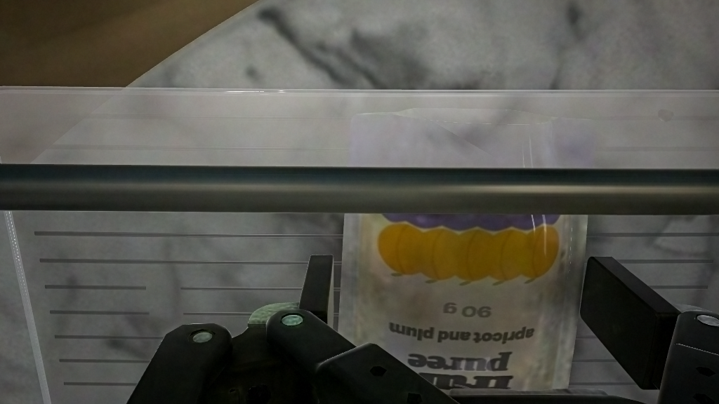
- How far does the surface at (392, 77) sit from the gripper fingertips in centimetres?
- Approx. 6.5 centimetres
- how far sideways is the surface at (255, 67) from the tool tip
Measure in centimetres.
- 6.2 centimetres left
- Tool frame: the surface at (255, 67)'s up/down offset from the tool axis in centimetres?
- 6.4 centimetres up
